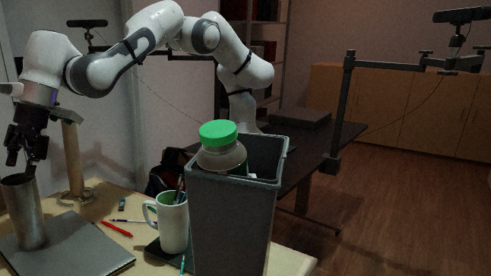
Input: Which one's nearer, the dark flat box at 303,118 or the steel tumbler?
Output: The steel tumbler, I think.
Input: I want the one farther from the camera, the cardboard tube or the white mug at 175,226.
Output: Probably the cardboard tube.
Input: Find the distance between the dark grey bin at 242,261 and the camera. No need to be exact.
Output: About 21 inches.
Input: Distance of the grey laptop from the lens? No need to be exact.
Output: Roughly 31 inches from the viewpoint.
